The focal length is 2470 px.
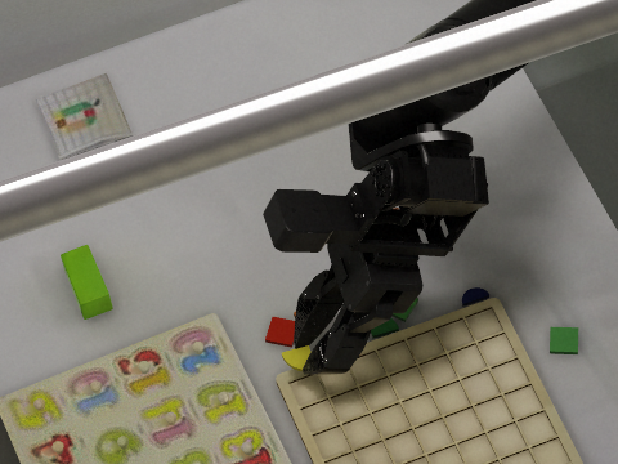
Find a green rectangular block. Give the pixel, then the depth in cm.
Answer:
(90,299), 235.2 cm

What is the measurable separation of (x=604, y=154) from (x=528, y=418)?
52.0 centimetres

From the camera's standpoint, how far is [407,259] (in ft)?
7.007

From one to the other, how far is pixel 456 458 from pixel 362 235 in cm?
28.0

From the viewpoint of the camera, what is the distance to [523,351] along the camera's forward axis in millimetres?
2315

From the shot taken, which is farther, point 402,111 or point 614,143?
point 614,143

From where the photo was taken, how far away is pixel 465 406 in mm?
2287

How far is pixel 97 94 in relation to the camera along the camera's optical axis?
2518 millimetres

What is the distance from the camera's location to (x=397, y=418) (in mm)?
2289

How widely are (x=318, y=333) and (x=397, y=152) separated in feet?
0.867

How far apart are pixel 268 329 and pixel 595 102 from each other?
0.495 meters

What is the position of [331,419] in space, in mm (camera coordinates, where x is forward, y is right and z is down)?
(2293, 21, 174)

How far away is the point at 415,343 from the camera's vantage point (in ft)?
7.647

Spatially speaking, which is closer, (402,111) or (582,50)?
(402,111)

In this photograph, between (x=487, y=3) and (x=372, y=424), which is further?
(x=372, y=424)

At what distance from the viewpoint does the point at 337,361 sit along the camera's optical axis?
7.259ft

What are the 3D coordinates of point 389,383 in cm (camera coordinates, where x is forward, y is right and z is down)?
(230.9, 7.5, 14.1)

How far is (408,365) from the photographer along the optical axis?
2.318 metres

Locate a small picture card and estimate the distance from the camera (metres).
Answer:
(88,101), 2.514 metres
